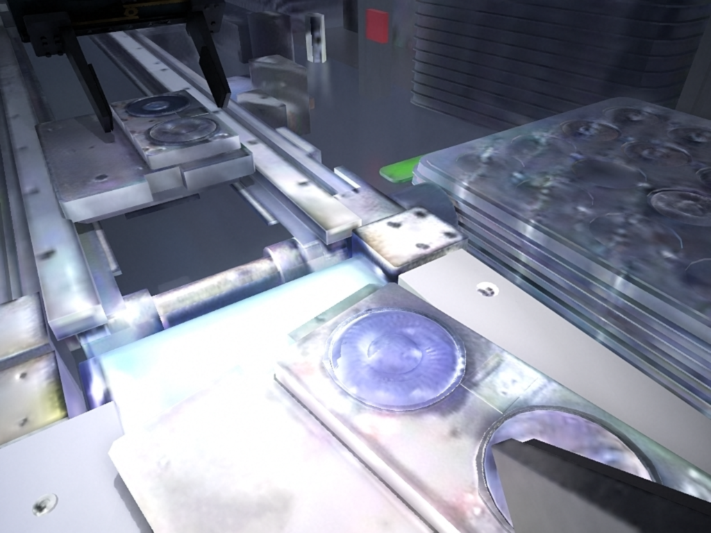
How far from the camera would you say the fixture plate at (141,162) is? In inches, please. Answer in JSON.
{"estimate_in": 13.1}

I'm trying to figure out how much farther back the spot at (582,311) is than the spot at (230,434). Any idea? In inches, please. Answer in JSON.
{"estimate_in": 5.2}

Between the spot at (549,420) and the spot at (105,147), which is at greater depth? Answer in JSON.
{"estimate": "spot at (105,147)"}

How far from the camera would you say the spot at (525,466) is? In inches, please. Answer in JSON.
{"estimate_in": 2.8}

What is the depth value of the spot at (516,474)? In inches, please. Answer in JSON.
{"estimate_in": 2.9}

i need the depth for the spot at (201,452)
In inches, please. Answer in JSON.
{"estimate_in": 6.2}

